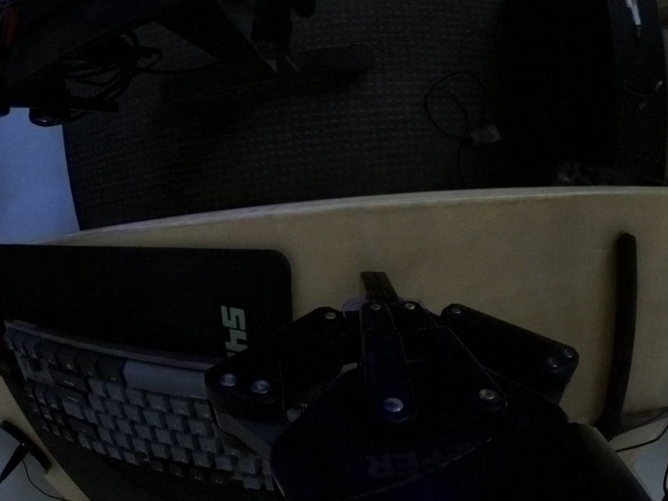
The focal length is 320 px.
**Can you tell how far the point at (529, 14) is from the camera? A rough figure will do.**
I'd estimate 0.61 metres.

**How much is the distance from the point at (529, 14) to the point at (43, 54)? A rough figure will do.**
About 1.05 metres, straight-line.

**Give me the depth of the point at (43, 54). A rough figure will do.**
About 0.15 metres from the camera.

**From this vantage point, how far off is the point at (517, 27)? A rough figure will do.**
Close to 0.69 metres.

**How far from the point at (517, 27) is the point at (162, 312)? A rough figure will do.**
Roughly 1.09 metres.

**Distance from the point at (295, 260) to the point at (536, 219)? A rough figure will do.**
I'd say 0.16 metres.

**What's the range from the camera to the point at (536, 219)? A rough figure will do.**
That's 0.18 metres.

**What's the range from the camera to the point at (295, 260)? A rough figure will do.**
Looks like 0.19 metres.

